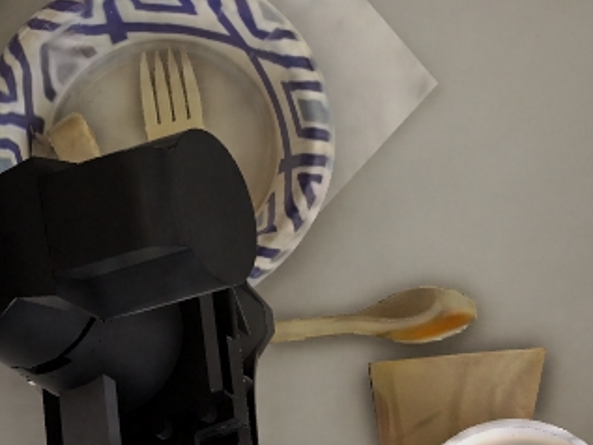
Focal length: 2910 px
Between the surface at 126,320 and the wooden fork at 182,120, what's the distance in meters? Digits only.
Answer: 0.2
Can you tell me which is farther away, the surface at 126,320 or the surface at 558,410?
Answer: surface at 558,410
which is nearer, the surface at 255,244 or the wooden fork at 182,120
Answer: surface at 255,244
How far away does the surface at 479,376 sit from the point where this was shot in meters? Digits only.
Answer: 1.3
